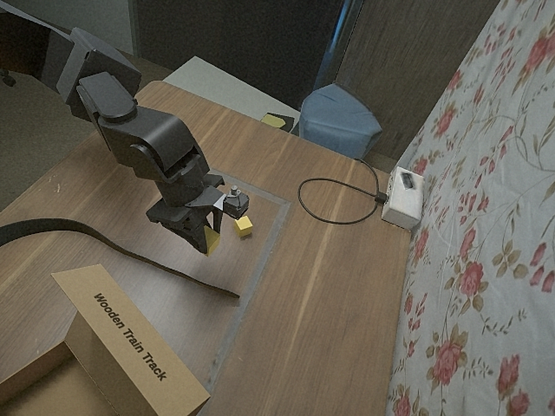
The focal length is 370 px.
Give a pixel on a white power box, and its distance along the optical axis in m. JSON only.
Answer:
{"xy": [408, 185], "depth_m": 0.838}

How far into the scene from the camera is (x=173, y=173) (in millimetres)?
467

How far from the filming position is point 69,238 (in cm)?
64.9

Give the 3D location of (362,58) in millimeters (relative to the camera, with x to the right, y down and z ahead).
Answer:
(446, -780, 1943)

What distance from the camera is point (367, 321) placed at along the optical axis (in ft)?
2.194

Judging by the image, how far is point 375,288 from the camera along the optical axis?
0.714 metres

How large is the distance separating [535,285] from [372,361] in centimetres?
32.9

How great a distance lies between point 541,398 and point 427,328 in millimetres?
245

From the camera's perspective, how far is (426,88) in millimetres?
1946

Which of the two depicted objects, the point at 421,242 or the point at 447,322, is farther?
the point at 421,242

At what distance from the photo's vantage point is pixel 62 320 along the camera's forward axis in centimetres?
56.7

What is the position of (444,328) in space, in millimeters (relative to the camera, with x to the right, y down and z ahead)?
(229, 165, 511)

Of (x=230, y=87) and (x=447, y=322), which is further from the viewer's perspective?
(x=230, y=87)

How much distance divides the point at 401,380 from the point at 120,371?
40.7 centimetres

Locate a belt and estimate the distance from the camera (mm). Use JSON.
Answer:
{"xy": [43, 224], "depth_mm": 638}

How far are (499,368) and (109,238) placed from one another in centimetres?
60.7

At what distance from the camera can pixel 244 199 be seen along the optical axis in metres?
0.463

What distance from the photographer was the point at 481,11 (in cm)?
162.6

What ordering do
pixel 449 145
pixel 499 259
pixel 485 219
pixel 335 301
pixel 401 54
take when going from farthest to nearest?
pixel 401 54 > pixel 449 145 > pixel 335 301 > pixel 485 219 > pixel 499 259

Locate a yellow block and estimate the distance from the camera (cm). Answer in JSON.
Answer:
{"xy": [215, 237], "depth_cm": 56.6}
